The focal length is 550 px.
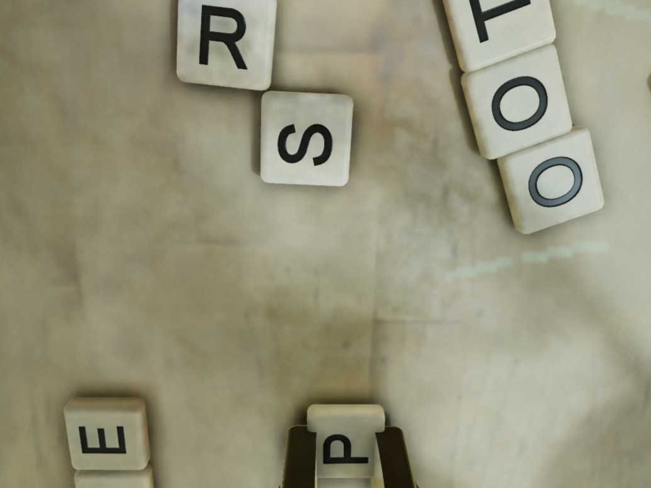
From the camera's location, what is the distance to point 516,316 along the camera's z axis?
134mm

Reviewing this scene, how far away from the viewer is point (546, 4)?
109mm

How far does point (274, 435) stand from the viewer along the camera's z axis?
0.142 metres

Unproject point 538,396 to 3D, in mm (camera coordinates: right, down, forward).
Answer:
(55, 39, 140)

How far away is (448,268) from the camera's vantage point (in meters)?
0.130

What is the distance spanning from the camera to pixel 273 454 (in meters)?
0.144

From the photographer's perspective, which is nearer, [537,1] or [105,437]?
[537,1]

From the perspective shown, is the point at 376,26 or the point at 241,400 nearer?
the point at 376,26

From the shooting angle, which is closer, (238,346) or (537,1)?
(537,1)

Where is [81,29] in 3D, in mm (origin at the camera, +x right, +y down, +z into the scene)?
(-51, -44, 115)

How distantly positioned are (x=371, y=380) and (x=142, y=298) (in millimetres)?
60

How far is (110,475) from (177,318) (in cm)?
4.6

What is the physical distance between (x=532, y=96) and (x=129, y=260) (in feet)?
0.316

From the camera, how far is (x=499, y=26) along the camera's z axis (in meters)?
0.110

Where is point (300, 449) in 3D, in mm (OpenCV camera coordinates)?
(-6, 48, 126)

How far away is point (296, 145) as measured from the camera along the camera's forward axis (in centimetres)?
11.6

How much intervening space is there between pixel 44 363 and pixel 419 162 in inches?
4.10

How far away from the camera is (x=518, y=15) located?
0.110 m

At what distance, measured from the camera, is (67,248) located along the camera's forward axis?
12.8cm

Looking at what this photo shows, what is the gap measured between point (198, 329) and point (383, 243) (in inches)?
1.96

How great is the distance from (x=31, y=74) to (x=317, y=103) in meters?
0.061
